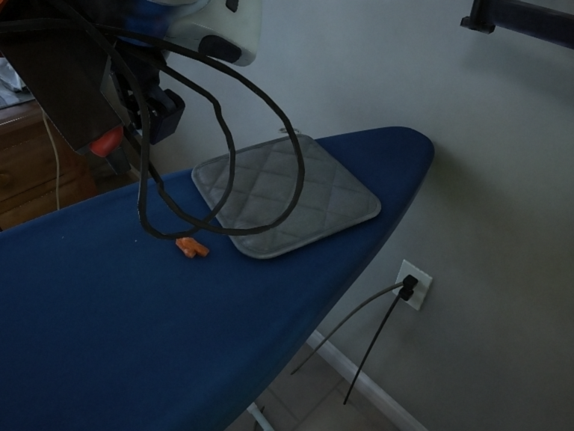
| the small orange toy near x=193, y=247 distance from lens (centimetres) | 47 |
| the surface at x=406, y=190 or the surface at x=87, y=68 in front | surface at x=87, y=68 |
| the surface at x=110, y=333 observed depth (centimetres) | 40 |
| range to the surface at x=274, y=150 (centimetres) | 62 |
